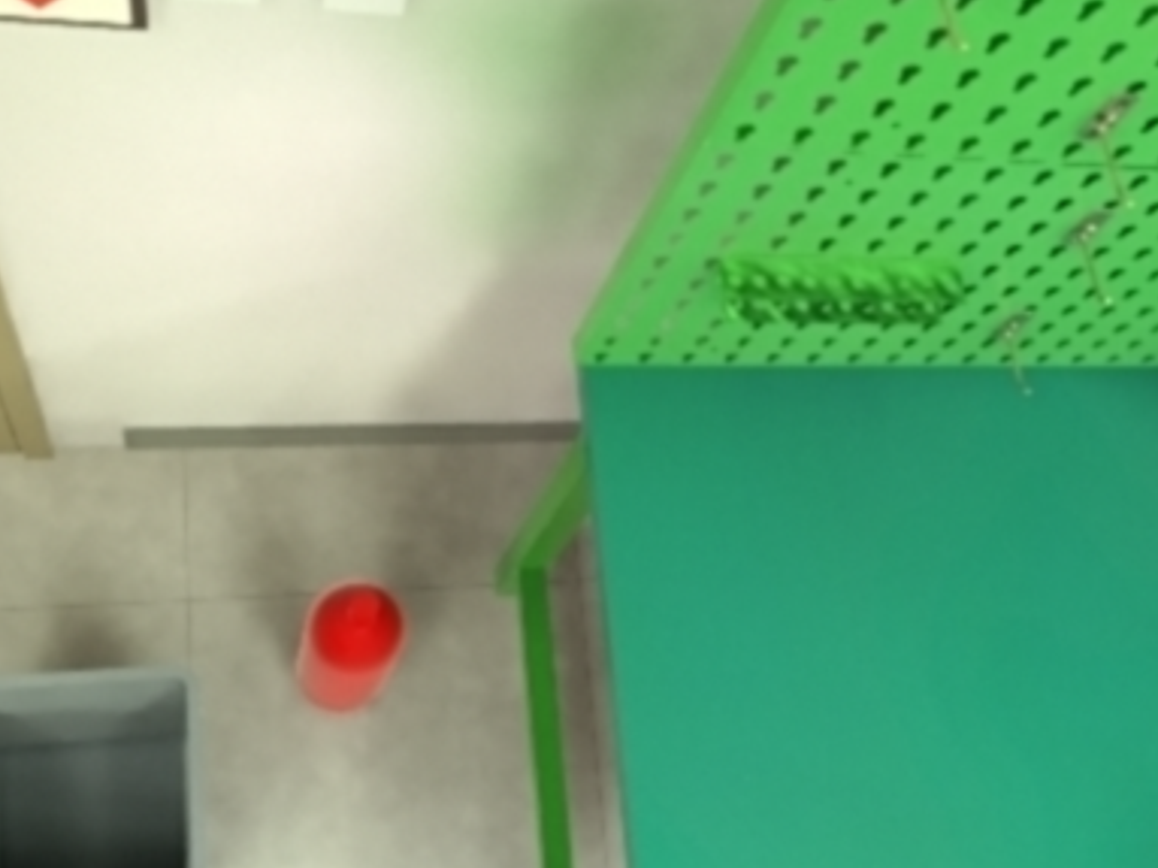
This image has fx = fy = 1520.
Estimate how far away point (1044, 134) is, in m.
1.282
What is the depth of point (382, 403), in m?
2.303
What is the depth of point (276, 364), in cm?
210.4
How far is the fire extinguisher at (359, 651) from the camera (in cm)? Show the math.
True size ≈ 13.5 cm
Opposite edges: (305, 624), (392, 668)
Apparent size = sqrt((392 - 305)^2 + (668 - 624)^2) = 97 px
Distance from the camera = focal length * true size / apparent size = 1520 * 13.5 / 97 = 211.5 cm
